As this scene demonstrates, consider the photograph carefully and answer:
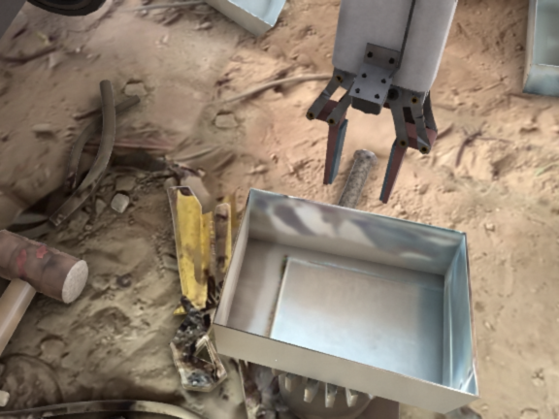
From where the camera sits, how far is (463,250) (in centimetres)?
62.3

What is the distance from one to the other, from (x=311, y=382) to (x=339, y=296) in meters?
0.071

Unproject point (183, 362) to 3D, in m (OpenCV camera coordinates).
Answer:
(-0.088, 0.140, 0.809)

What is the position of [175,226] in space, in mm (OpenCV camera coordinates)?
(-103, 17, 869)

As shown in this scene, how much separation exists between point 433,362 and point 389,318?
4.5 centimetres

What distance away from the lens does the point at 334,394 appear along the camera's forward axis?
0.637m

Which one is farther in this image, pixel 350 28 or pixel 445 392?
pixel 350 28

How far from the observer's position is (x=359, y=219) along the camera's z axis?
2.104 feet

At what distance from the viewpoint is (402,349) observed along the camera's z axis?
64.9 centimetres

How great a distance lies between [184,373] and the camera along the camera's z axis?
2.634 ft

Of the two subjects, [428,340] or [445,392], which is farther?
[428,340]

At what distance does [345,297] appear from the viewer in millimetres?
671

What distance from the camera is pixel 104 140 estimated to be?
93.0 centimetres

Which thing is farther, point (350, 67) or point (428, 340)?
point (350, 67)

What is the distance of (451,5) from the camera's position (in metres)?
0.660

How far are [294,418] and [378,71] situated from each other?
1.012 ft

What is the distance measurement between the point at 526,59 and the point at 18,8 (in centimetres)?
54.0
